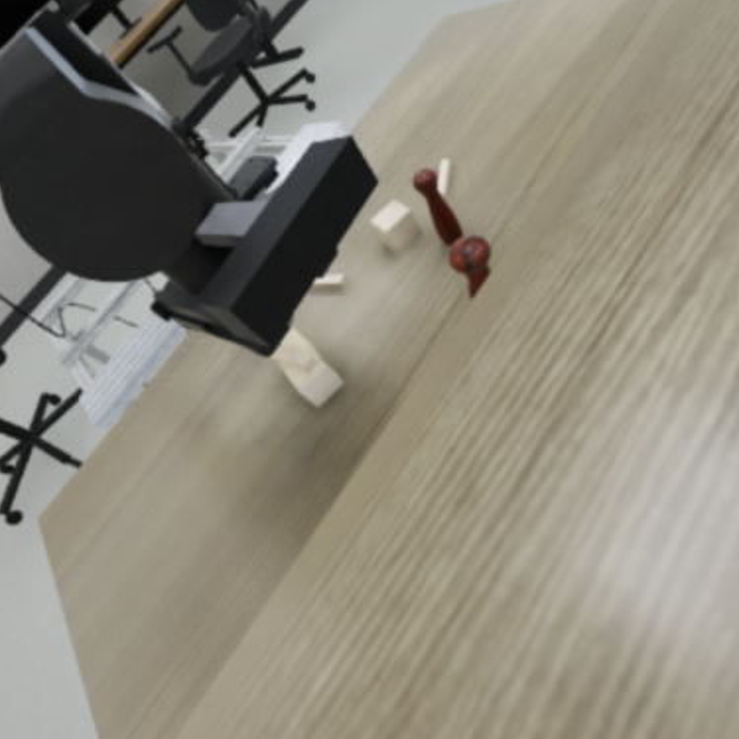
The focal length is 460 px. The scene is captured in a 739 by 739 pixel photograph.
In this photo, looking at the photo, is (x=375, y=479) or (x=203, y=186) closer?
(x=375, y=479)

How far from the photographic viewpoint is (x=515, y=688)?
118mm

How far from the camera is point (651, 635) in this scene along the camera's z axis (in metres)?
0.112

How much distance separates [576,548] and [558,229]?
11.4 centimetres

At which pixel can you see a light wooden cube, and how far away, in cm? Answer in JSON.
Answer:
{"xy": [395, 215], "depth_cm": 39.4}

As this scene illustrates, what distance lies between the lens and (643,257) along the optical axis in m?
0.157

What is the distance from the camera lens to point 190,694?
0.297 m

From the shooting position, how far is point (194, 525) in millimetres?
367

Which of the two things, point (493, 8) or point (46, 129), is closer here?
point (46, 129)

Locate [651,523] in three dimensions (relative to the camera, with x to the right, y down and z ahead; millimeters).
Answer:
(68, 37, 122)

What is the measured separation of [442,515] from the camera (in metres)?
0.146

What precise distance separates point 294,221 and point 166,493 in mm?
321

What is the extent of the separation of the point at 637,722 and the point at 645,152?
0.581 feet

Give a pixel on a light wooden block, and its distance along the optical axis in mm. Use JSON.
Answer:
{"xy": [322, 381], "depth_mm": 352}

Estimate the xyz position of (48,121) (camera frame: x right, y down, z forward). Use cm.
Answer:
(-8.9, -6.9, 11.6)

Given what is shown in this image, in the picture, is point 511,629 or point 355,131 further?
point 355,131

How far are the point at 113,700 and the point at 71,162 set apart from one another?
14.36 inches

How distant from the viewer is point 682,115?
17.8cm

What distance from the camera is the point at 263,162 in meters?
0.606
